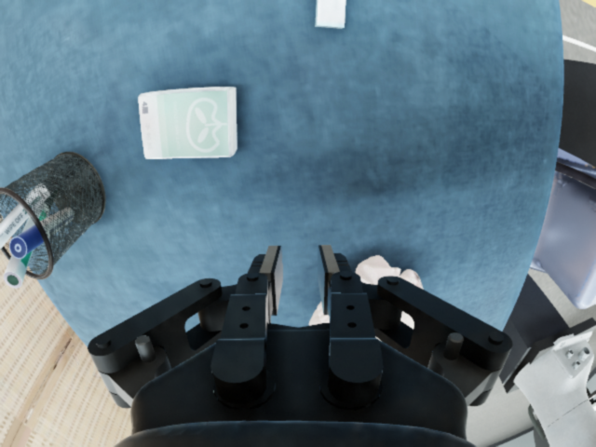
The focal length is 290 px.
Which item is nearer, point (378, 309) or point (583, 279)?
point (378, 309)

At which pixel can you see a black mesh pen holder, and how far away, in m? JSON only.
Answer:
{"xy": [92, 195], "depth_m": 0.224}

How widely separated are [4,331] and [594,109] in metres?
1.217

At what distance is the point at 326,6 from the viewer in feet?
0.538

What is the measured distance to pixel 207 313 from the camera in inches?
4.21

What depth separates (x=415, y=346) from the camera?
91 mm

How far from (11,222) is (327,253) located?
26.4 cm

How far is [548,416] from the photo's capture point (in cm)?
30.7

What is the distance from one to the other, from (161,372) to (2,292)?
2.609 ft

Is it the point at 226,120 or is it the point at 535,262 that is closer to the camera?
the point at 226,120

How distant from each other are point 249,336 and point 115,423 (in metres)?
1.086

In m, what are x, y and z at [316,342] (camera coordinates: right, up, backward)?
(0.005, -0.034, -0.078)

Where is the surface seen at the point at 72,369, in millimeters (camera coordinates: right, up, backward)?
(-688, -444, -615)

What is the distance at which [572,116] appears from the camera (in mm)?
266

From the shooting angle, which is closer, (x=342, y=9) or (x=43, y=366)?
(x=342, y=9)

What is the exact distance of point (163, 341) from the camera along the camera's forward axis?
0.276ft

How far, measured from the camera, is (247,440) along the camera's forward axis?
0.024 m

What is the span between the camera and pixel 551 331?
0.413m
